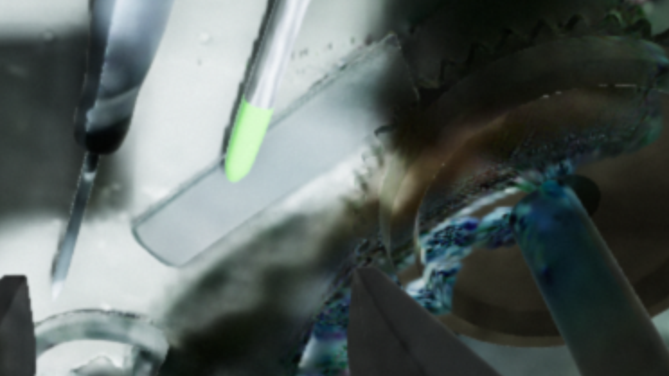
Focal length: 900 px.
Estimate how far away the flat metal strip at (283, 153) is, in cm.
35.7
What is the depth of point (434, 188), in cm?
33.9
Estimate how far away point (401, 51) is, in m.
0.316
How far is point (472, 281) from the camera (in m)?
0.365
